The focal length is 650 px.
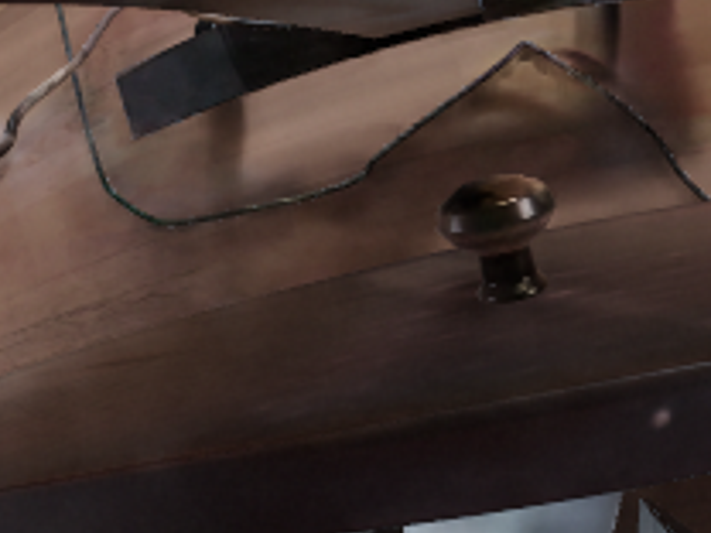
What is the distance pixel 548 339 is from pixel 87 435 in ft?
0.333

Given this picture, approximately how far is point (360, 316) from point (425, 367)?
0.042 m

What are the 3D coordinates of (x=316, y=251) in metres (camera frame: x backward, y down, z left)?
(-0.771, -0.019, 0.047)

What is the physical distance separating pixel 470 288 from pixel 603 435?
6.2 cm

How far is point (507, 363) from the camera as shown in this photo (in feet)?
0.335

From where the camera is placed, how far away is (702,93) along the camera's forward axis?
2.044 ft

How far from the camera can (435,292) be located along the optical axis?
15.1 centimetres

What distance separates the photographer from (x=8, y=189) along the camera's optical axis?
833 mm

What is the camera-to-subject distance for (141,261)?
2.698ft

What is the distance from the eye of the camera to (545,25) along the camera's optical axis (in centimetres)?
64.3

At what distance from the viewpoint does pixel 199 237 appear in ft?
2.611

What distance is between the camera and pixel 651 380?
84 millimetres

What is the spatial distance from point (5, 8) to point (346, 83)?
1.632 ft

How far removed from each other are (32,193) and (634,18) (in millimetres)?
777

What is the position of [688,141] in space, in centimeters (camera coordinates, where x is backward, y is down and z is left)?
(-64.2, -15.1, -35.8)

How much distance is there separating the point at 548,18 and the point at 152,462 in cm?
65.4

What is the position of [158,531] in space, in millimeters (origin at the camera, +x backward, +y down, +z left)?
(-114, 49, 40)

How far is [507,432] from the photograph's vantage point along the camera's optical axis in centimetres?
9.2
